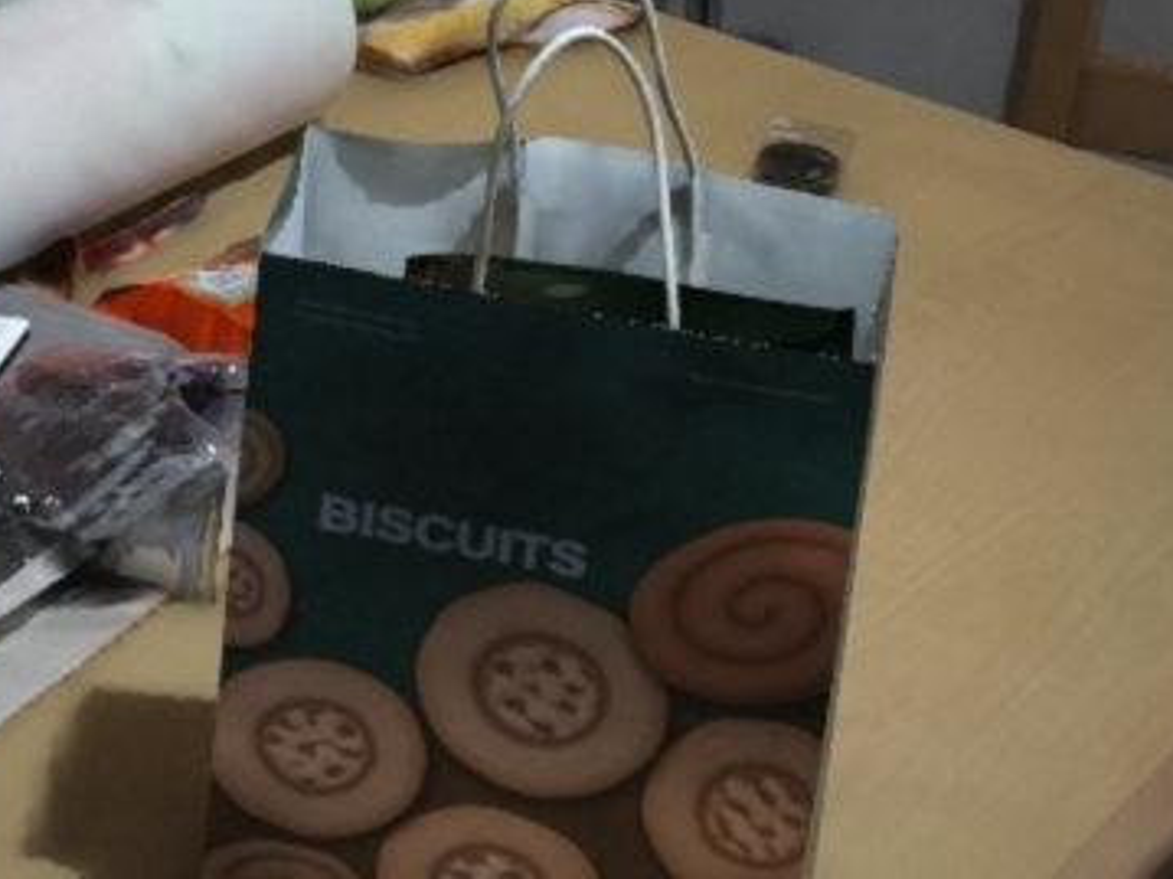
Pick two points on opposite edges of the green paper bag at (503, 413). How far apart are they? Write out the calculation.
True span ≈ 21.3 cm
Opposite edges: (245, 388), (871, 449)
Span in pixels = sqrt((871 - 245)^2 + (449 - 388)^2) = 629 px
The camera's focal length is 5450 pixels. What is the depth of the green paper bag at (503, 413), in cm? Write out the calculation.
Distance from the camera = focal length * true span / span in pixels = 5450 * 21.3 / 629 = 184.6 cm
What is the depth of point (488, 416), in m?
1.829
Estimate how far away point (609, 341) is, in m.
1.807
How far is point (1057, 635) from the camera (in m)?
2.188
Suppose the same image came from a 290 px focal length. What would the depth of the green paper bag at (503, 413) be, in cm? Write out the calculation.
Distance from the camera = focal length * true span / span in pixels = 290 * 21.3 / 629 = 9.8 cm
